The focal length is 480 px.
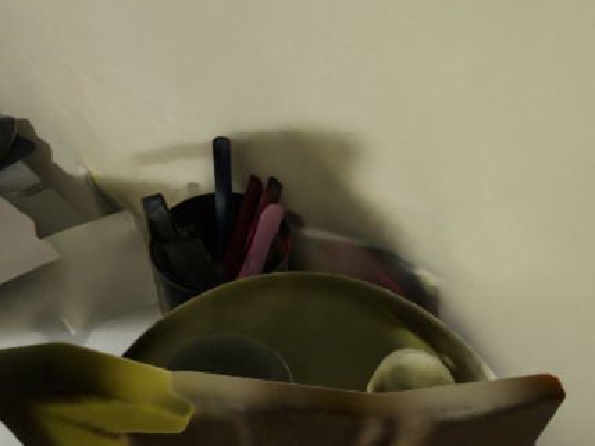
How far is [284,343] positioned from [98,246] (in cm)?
22.2

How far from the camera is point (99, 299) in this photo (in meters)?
0.336

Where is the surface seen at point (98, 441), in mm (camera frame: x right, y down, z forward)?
(-26, 29, 65)

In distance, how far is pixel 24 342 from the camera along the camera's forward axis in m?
0.312

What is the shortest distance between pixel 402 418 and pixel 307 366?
0.164m

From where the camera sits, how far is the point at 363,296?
180 millimetres

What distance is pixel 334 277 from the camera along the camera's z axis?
0.180 m

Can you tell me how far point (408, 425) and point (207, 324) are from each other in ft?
0.413

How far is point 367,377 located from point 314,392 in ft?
0.525

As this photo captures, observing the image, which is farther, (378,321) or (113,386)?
(378,321)

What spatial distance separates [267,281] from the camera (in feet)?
0.591

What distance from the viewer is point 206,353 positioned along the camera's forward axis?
0.136 m

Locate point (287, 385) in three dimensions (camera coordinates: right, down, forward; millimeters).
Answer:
(-1, 21, 64)

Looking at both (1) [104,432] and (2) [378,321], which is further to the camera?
(2) [378,321]

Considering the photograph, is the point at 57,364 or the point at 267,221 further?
the point at 267,221

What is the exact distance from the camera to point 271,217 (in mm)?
237

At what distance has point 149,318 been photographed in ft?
1.070
